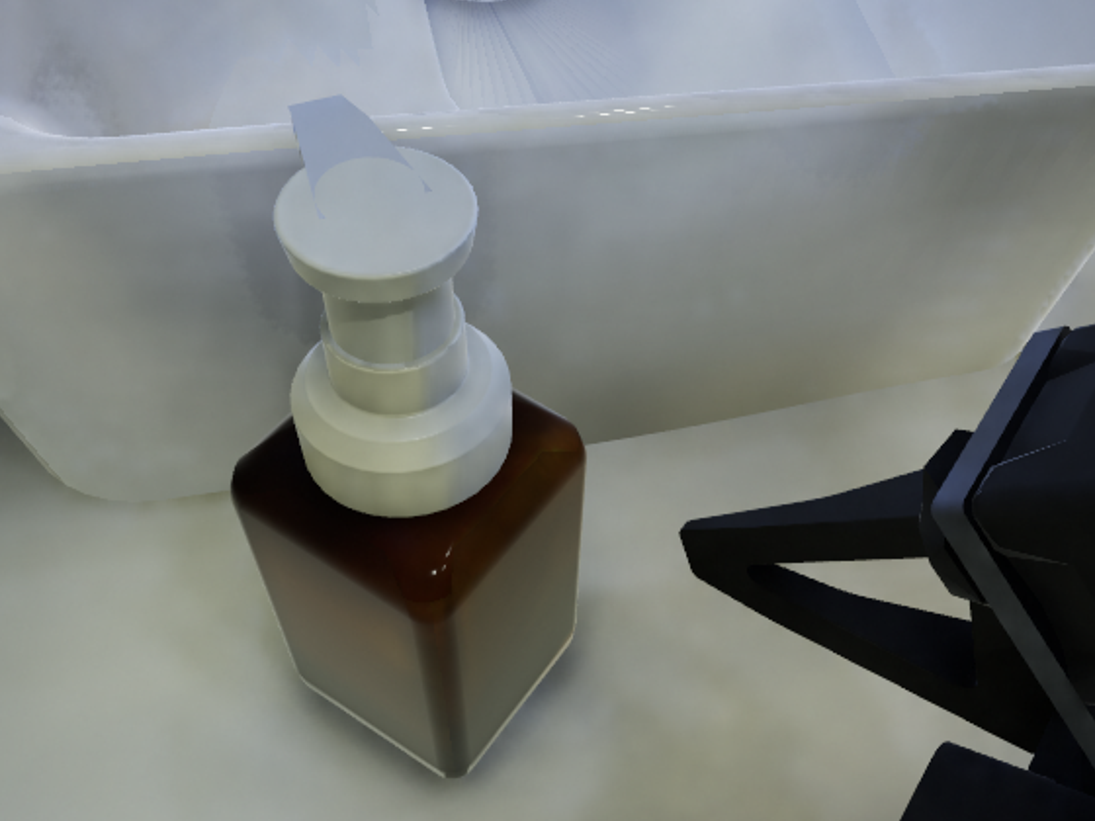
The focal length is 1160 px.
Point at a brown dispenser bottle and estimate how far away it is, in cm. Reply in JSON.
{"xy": [487, 585], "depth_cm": 24.6}
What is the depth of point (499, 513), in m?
0.242
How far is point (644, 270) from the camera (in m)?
0.313
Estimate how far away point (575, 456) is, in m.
0.257
